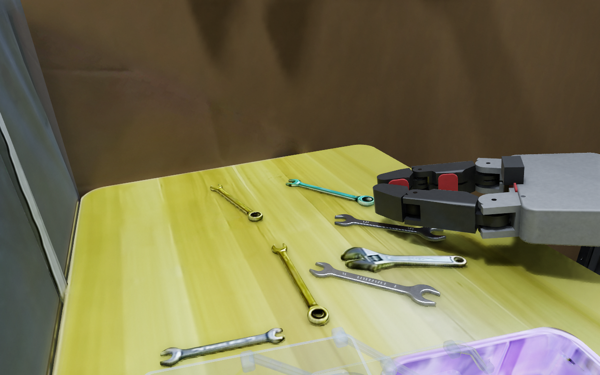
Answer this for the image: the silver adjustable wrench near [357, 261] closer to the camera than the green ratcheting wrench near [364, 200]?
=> yep
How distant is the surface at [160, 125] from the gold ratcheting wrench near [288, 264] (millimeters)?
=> around 421 millimetres
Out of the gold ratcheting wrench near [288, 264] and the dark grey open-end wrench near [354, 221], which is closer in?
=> the gold ratcheting wrench
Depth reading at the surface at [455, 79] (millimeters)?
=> around 1004 millimetres
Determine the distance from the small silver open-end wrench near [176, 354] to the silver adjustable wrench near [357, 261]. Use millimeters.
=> around 235 millimetres
